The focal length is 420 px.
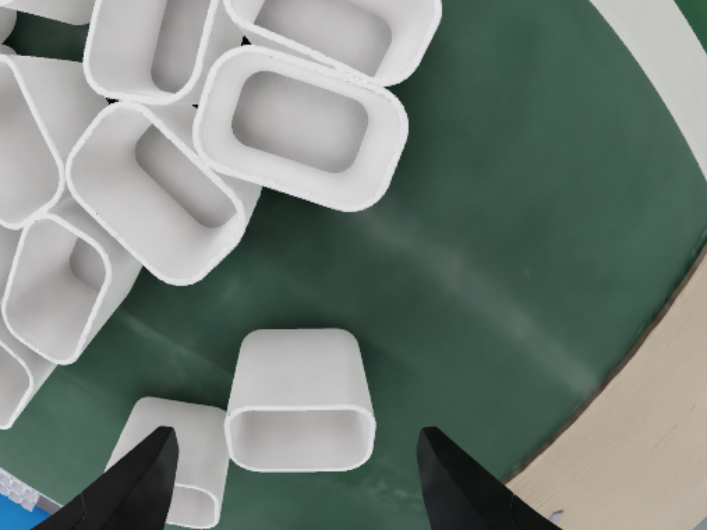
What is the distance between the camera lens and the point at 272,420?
0.440ft

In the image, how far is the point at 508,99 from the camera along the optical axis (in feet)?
0.41

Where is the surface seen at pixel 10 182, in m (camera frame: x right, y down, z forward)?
(-0.091, -0.023, 0.084)

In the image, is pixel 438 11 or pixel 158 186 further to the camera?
pixel 158 186

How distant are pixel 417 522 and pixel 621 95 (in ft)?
0.73

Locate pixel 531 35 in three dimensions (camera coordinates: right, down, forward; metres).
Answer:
(0.061, -0.075, 0.116)

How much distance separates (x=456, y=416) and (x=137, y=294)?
13.7 centimetres

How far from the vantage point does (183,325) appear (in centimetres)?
13.9

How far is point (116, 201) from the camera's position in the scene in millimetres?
91

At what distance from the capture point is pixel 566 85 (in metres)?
0.12

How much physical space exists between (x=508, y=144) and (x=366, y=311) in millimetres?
75

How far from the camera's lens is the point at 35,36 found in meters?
0.10

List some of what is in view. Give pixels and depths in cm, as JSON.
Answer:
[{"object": "long flat rail", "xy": [636, 9], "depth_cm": 11.4}, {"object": "white plastic housing", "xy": [286, 391], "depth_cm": 11.1}, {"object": "flat beige board", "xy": [686, 407], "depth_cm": 19.3}]

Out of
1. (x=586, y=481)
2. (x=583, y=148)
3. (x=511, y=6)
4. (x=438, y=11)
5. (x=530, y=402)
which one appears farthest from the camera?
(x=586, y=481)

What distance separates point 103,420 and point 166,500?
89 millimetres

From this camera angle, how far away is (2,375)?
0.12 m

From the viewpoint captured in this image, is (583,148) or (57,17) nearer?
(57,17)

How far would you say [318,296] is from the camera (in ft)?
0.46
